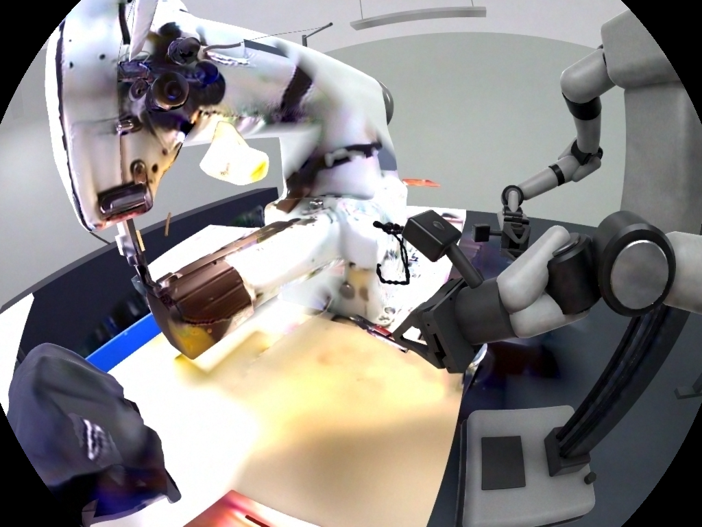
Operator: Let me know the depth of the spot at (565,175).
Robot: 511 millimeters
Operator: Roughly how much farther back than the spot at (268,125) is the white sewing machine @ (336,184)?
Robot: 141 millimeters
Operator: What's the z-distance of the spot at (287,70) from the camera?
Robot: 203 millimeters
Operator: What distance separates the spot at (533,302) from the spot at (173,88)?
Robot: 291 millimeters
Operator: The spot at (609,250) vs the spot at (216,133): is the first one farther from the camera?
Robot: no
